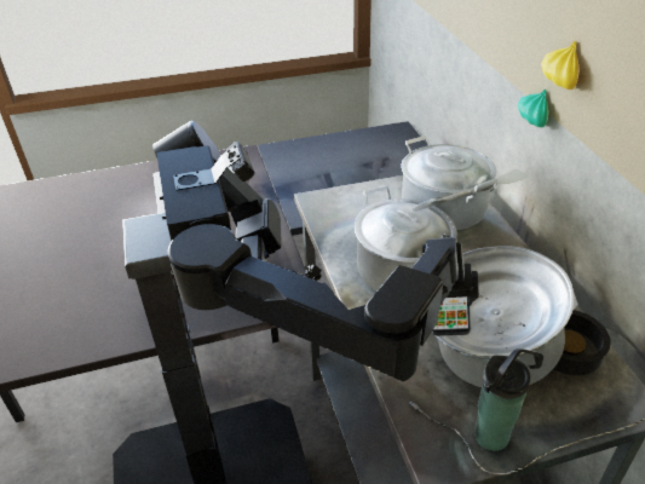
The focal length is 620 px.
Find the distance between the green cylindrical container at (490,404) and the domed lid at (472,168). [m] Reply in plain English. Around 0.8 m, point to point.
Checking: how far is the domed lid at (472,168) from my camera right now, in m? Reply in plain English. 1.7 m from the camera.
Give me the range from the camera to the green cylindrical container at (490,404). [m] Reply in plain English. Approximately 1.2 m.
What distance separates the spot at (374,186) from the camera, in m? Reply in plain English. 2.0 m, roughly.
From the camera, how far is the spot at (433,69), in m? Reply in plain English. 2.4 m, roughly.
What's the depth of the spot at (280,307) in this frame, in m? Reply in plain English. Maybe 1.0 m.
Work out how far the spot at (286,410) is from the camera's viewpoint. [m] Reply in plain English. It's 2.2 m away.
